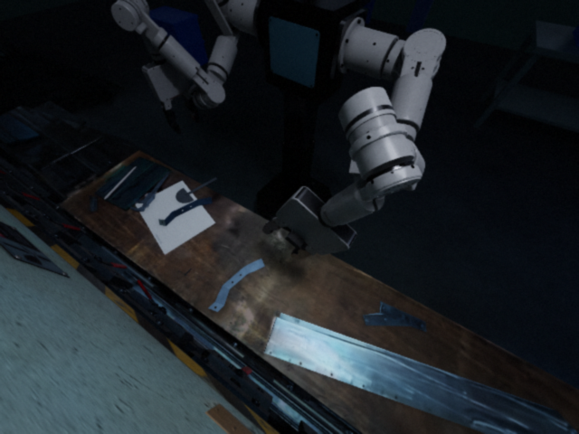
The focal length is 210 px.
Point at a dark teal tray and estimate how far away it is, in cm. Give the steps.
Pixel: (136, 192)
Endpoints: (109, 202), (156, 163)
Size in the image = sqrt((156 - 109)^2 + (202 - 163)^2) = 61 px
Real size: about 26.4 cm
Depth = focal length * real size / size in the image = 210 * 26.4 / 61 = 90.9 cm
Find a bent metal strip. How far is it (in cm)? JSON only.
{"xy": [224, 289], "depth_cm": 73.6}
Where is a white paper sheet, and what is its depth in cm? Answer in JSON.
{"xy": [163, 206], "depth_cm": 91.6}
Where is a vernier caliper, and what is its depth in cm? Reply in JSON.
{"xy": [145, 203], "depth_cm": 91.5}
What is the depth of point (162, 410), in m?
0.16
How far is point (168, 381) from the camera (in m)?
0.21
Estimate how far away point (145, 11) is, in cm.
70.2
